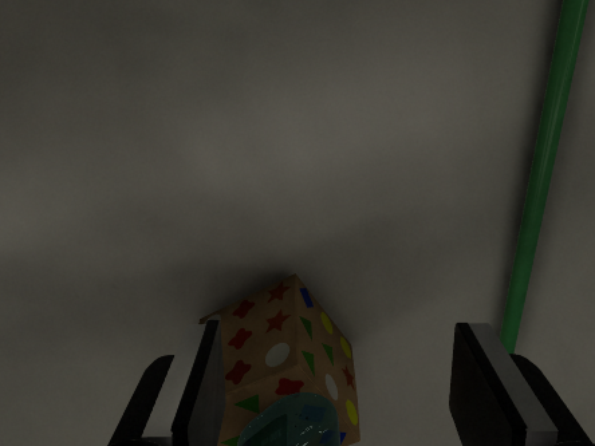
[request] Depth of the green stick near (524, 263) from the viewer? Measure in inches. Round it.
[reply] Approximately 10 in.
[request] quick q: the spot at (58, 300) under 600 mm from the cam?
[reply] yes
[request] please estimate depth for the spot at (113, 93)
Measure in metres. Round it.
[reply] I'd estimate 0.21 m.
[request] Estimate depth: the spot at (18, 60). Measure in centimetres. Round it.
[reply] I'd estimate 20 cm.
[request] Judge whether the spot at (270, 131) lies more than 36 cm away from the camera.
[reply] no
